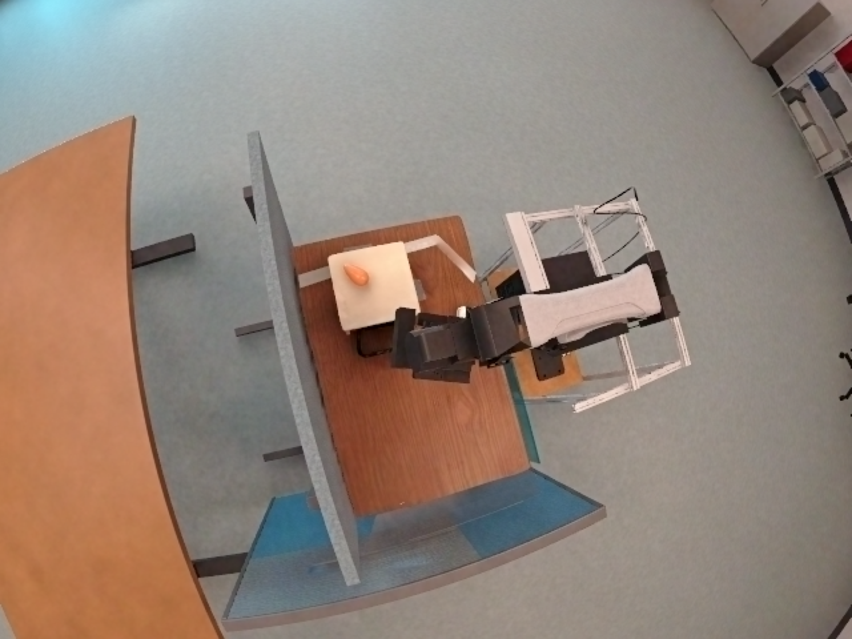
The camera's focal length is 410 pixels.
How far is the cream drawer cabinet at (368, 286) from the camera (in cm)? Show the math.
Real span ≈ 15.1 cm
Edge pixels: (335, 295), (412, 276)
Span in pixels = √((412 − 335)² + (295 − 276)²) = 79 px
Depth = focal length × real span ÷ span in pixels = 410 × 15.1 ÷ 79 = 78.4 cm
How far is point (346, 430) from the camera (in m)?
0.803
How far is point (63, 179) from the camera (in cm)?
76.4
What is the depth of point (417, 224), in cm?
92.1
